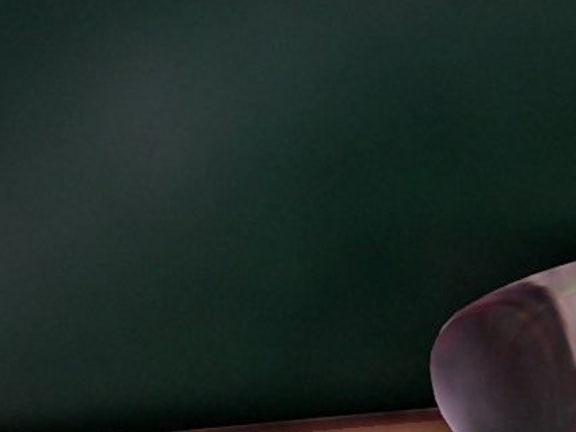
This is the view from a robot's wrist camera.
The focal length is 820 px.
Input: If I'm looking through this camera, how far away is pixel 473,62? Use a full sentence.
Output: The distance between the lens and pixel 473,62 is 7 cm.
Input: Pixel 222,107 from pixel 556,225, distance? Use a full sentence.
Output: Measured in 3D, the distance from pixel 222,107 to pixel 556,225 is 4 cm.
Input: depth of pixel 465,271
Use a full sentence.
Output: The distance from the camera to pixel 465,271 is 9 cm.
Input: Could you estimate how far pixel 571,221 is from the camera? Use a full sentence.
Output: From where the picture was taken, pixel 571,221 is about 8 cm away.
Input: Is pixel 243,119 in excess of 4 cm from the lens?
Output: yep
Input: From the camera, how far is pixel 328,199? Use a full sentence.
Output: Looking through the camera, pixel 328,199 is about 8 cm away.
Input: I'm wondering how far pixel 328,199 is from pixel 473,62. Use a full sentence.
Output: The distance from pixel 473,62 to pixel 328,199 is 2 cm.
